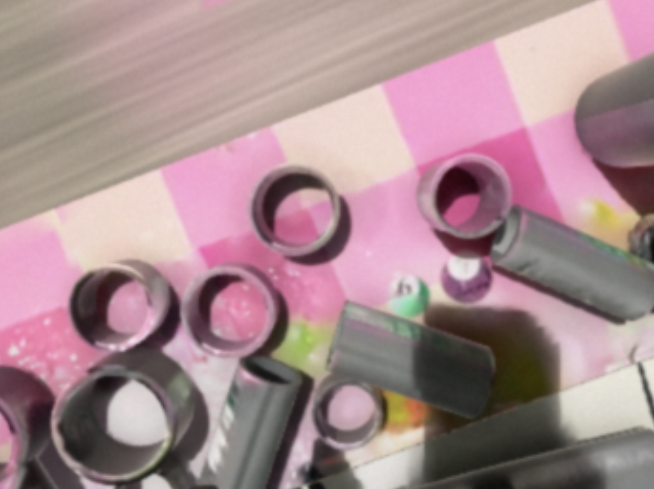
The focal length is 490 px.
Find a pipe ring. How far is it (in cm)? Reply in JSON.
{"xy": [297, 251], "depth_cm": 14.4}
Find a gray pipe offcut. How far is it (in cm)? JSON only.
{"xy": [603, 268], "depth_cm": 13.9}
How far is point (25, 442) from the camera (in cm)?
14.4
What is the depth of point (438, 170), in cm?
13.2
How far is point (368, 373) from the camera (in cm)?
13.8
